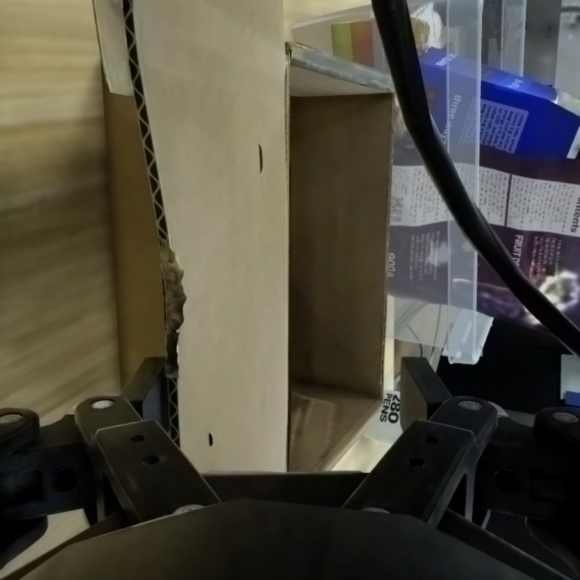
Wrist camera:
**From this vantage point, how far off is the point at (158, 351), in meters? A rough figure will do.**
0.33 meters.

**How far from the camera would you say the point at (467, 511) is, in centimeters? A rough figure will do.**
11 centimeters.

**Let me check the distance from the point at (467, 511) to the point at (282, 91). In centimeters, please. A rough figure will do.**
20 centimeters.

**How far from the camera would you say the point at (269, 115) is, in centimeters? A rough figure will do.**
24 centimeters.

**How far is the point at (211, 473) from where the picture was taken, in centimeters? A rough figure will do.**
11 centimeters.

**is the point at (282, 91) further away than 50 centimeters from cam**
No.

